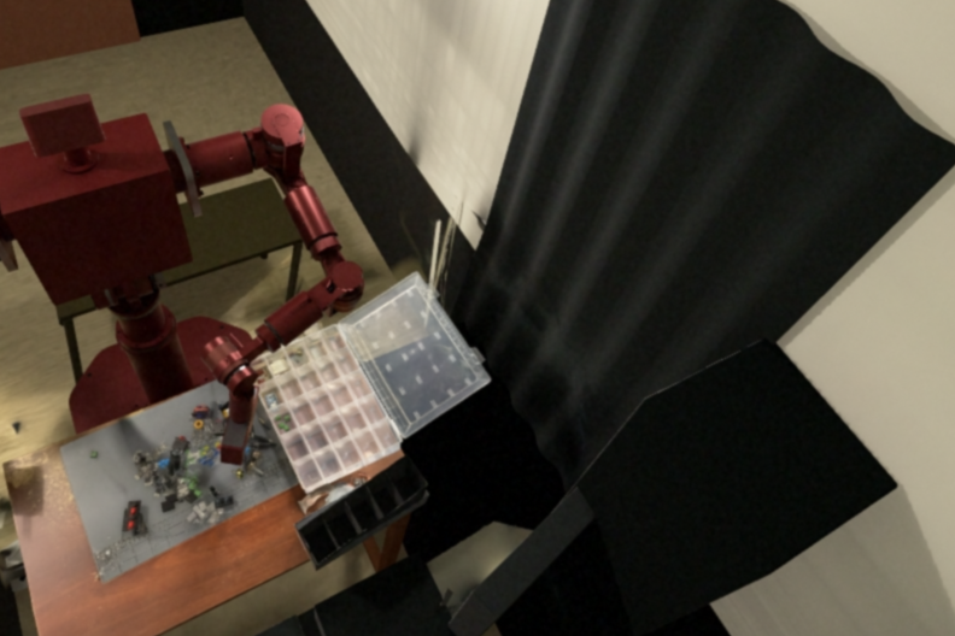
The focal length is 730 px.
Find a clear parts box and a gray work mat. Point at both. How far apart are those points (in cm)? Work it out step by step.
Clear parts box: pixel (384, 343), depth ~ 175.3 cm
Gray work mat: pixel (162, 423), depth ~ 163.2 cm
Difference in the image plane ~ 51.5 cm
Depth difference = 175.3 - 163.2 = 12.1 cm
Straight-line distance = sqrt(difference in the image plane**2 + depth difference**2) = sqrt(51.5**2 + 12.1**2) = 52.9 cm
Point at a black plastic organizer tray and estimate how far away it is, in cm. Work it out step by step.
Location: (365, 512)
Edge pixels: (304, 548), (421, 474)
Apparent span = sqrt((421 - 304)**2 + (548 - 474)**2) = 138 px
Real span ~ 27.9 cm
Depth = focal length * real span / apparent span = 730 * 27.9 / 138 = 147.6 cm
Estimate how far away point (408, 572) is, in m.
1.557
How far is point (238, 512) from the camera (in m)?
1.538
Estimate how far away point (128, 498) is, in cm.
152.8
